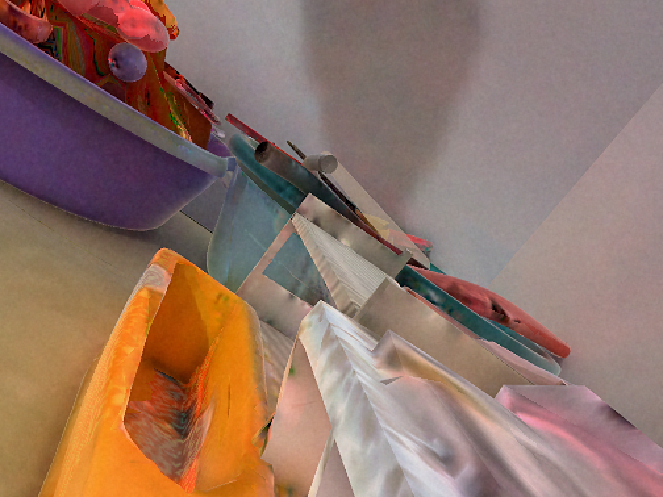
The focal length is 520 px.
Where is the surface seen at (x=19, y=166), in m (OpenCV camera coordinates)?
(-0.229, -0.058, 0.359)

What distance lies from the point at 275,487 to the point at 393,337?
0.07 m

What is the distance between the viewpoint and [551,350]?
1.372 ft

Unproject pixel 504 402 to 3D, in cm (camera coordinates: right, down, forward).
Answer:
(4.6, 4.3, 14.1)

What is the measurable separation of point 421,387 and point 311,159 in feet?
0.83

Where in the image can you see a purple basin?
(40, 132)

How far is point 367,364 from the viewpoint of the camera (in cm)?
11.7

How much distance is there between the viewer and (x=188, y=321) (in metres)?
0.27

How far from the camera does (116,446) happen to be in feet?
0.39

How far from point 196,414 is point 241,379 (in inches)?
1.77

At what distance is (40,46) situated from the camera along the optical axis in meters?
0.34

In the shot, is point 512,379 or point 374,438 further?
point 512,379

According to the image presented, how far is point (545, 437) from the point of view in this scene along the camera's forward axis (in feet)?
0.41

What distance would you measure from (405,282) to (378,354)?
215 millimetres

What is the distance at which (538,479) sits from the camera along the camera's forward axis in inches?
3.81

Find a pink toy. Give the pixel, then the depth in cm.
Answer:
(132,24), 36.9 cm

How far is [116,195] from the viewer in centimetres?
40.2

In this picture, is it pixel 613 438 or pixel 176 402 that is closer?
pixel 613 438

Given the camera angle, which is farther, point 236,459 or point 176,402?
point 176,402
